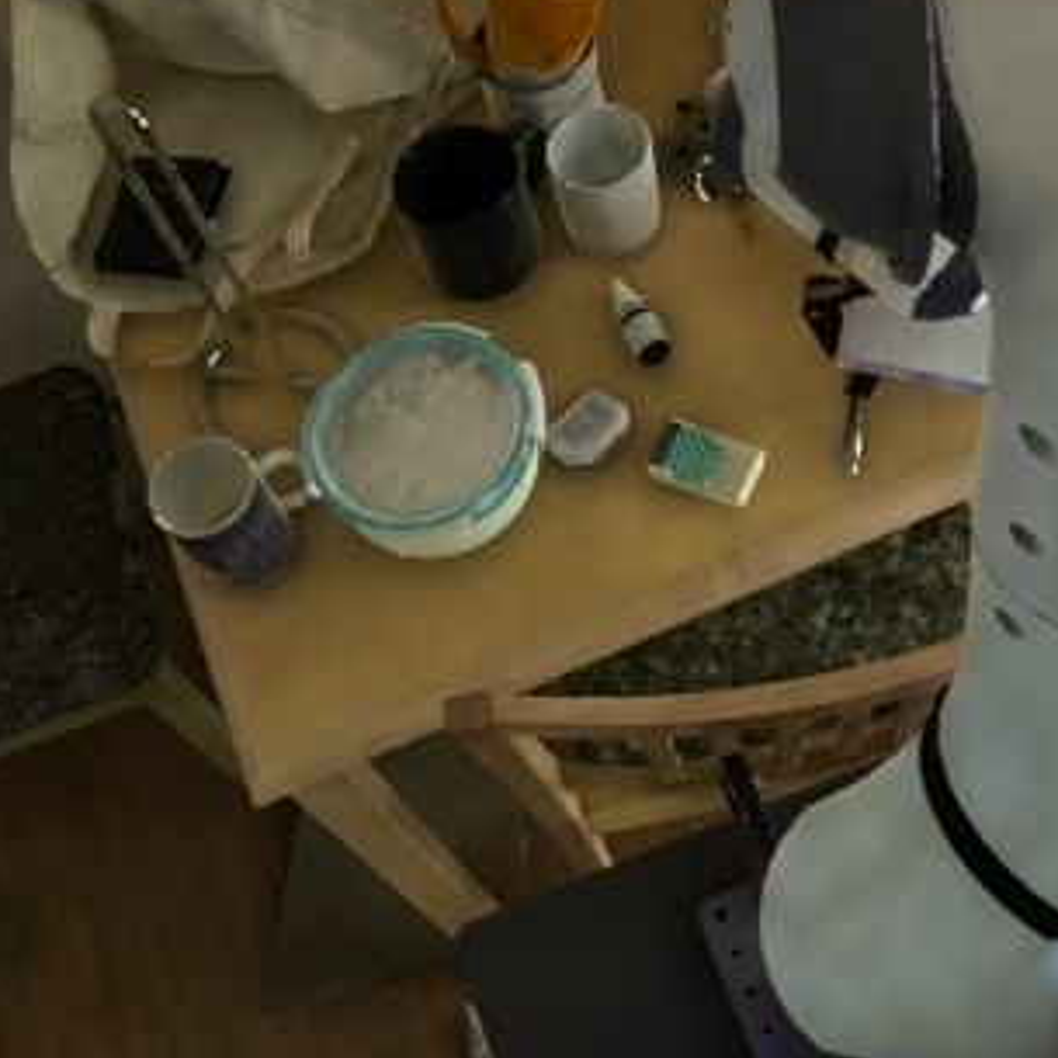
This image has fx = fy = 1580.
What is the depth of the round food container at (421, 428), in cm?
111.8
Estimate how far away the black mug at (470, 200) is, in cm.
114.3
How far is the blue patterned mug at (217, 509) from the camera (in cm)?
110.8
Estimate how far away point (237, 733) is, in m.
1.120
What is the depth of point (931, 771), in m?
0.527
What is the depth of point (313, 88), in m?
1.208
